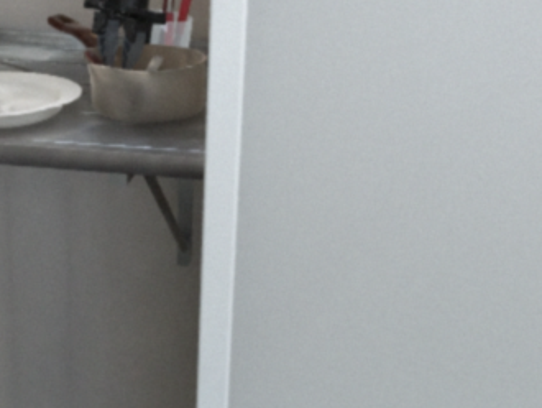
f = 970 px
Prompt: Please report the distance between the lens and point (204, 37). Use m.
Response: 1.70 m.

Prompt: the camera and the white plate at (28, 106) less than 0.6 m apart?
Response: No.

Prompt: From where this photo was taken, how far away is point (427, 310) in m?
Response: 1.03 m.

Prompt: State how much farther from the camera point (146, 96) is than point (280, 73). Use m.
Response: 0.39 m.

Prompt: In the actual world, point (427, 310) is how far from point (204, 37) in m?
Response: 0.84 m.

Prompt: Depth difference? point (76, 28) vs. point (506, 374). Use m.
Response: 0.47 m.

